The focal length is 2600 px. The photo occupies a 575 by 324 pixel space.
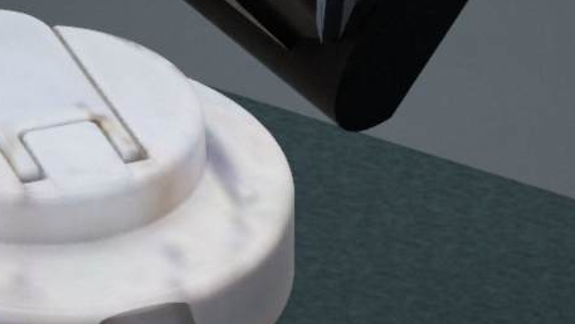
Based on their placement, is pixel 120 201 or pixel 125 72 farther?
pixel 125 72

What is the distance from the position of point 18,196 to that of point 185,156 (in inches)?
1.20

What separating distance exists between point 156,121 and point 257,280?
3.3cm

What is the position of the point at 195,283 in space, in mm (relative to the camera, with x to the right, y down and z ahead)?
(-15, 19, 416)

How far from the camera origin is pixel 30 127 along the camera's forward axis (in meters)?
0.432

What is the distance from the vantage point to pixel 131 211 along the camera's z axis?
1.390 feet

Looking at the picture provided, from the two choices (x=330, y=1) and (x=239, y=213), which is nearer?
(x=239, y=213)

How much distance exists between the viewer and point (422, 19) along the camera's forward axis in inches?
36.75

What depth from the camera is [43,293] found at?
1.347 feet

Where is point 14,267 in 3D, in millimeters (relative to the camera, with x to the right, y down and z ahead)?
(-44, 17, 416)

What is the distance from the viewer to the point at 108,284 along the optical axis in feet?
1.357

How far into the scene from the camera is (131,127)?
1.425 feet

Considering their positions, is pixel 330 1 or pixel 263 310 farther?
pixel 330 1

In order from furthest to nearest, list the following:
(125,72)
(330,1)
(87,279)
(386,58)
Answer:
1. (386,58)
2. (330,1)
3. (125,72)
4. (87,279)

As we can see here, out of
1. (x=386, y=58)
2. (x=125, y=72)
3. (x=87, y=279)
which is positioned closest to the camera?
(x=87, y=279)

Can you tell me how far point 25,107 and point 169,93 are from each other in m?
0.025

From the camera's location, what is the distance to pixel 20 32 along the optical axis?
45.8 centimetres

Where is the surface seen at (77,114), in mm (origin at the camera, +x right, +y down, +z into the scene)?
(-35, -8, 437)

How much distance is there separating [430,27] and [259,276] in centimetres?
52.6

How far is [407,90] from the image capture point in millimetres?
968

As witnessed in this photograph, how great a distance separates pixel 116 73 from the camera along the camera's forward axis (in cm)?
44.8

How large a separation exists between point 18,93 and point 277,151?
4.6 cm
